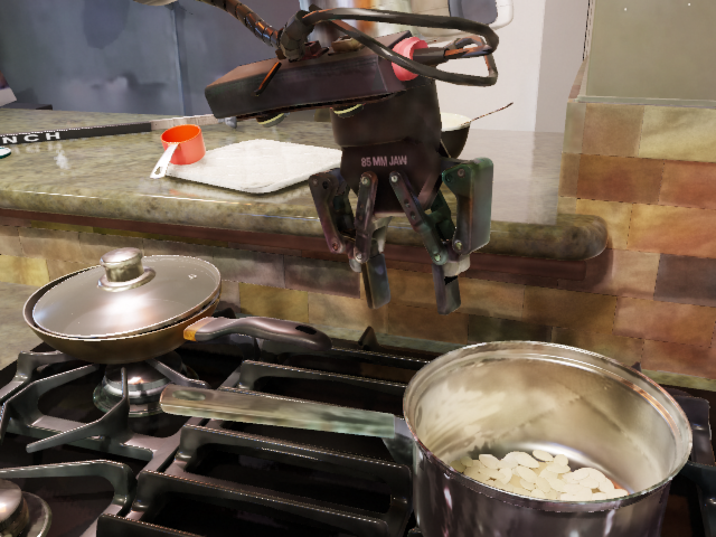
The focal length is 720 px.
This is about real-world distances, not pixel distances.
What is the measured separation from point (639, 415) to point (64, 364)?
0.597 metres

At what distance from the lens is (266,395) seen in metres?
0.660

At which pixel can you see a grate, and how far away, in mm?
[33,384], 682 mm

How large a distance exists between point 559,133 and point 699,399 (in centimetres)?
59.4

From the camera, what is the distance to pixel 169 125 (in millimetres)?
1199

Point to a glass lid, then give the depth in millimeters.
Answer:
(150, 298), 716 millimeters

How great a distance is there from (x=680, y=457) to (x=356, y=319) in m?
0.502

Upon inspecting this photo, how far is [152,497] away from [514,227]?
42.6 centimetres

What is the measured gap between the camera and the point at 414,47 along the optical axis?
1.194 ft

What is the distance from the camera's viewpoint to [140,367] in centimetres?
75.3

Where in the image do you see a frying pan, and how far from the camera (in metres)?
(143, 345), 0.686 metres

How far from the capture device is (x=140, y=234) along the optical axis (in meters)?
0.948

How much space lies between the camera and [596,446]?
1.795 ft

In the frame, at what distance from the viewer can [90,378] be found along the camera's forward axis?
796 millimetres

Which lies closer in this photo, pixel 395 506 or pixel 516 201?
pixel 395 506

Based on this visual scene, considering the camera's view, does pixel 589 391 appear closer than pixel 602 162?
Yes

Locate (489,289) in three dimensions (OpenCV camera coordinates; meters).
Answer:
(0.151, 0.024, 0.826)

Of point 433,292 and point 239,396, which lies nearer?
point 239,396

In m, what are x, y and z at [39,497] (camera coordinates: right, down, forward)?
(-0.272, 0.195, 0.614)

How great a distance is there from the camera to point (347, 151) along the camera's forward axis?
1.640 feet
